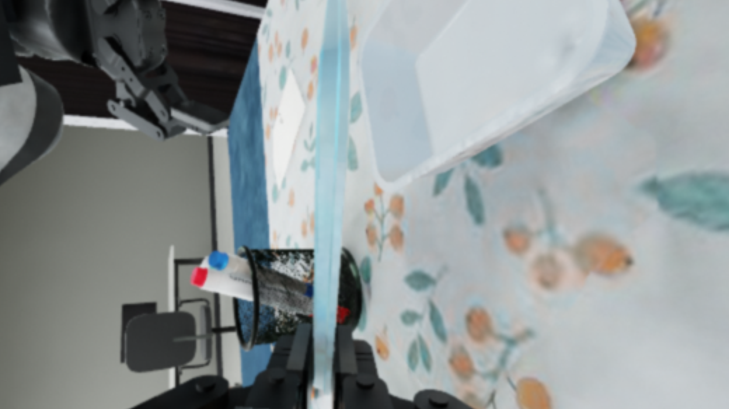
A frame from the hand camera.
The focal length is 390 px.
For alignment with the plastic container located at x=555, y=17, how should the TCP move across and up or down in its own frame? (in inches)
Go 4.0 in right and 5.4 in up.
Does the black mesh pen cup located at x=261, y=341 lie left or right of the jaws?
Left!
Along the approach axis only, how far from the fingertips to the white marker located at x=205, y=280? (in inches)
About 5.5 in, forward only.
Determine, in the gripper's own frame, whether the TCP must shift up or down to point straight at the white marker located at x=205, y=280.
Move the gripper down.
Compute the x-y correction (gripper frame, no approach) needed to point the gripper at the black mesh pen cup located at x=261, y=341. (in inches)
It's 2.2 in left and 2.9 in down.
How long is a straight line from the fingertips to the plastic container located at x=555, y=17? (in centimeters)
Around 17.9 cm, I'd say.
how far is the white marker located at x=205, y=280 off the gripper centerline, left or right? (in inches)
Close to 3.6 in left.
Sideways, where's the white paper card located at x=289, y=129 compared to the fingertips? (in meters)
Maybe 0.058 m left.
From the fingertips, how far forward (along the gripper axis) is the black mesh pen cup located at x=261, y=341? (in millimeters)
About 168 mm, forward only.
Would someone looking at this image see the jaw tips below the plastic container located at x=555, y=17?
Yes.
